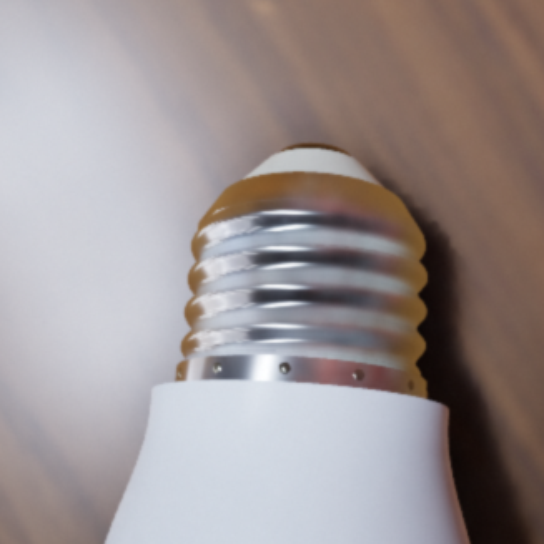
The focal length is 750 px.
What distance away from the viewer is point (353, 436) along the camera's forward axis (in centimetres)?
6.2

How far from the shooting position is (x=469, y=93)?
0.092m

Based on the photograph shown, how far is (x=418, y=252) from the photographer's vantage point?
0.077 meters

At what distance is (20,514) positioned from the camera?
0.316 ft

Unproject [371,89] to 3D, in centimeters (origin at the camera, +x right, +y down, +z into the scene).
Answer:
(1.2, -2.2, 9.3)

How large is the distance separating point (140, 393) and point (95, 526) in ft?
0.060

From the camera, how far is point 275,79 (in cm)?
9.4

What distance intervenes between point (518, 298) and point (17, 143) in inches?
2.58

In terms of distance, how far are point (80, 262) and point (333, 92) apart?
0.125ft

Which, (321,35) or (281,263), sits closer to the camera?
(281,263)

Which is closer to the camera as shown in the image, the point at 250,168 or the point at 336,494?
the point at 336,494

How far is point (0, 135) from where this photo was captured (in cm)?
9.7

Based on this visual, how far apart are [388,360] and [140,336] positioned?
0.038 meters

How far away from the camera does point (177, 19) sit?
9.5 centimetres

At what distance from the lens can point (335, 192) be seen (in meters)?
0.071

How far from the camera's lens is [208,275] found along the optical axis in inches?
2.89

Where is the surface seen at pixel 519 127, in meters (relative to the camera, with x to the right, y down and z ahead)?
(0.030, -0.017, 0.091)

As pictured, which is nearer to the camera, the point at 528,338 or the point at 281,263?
the point at 281,263

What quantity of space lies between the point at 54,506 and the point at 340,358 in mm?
51

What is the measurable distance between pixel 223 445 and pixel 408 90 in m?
0.052

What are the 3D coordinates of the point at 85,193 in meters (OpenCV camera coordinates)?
(-0.024, -0.010, 0.096)
